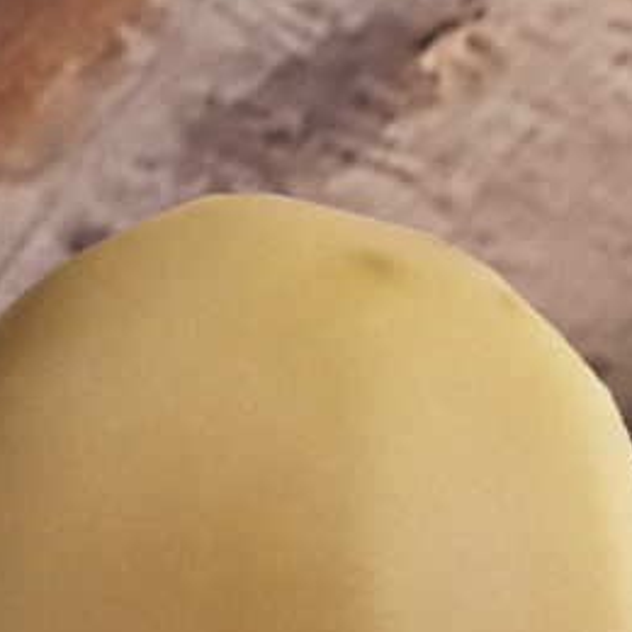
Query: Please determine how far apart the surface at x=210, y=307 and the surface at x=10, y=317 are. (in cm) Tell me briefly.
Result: Roughly 1.8 cm in a straight line.
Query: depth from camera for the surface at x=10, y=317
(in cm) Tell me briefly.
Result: It's roughly 10.1 cm from the lens.
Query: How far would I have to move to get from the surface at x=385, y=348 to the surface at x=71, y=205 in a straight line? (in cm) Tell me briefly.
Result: My estimate is 12.4 cm.
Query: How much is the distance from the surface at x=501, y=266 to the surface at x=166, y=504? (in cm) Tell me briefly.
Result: roughly 13.5 cm
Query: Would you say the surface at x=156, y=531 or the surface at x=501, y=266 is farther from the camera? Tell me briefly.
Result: That's the surface at x=501, y=266.
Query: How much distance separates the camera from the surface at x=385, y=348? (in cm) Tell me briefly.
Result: That's 9.2 cm.
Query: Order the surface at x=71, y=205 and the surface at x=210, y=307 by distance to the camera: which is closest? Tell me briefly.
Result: Closer: the surface at x=210, y=307
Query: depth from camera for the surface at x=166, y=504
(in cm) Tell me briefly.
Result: Roughly 8.6 cm.
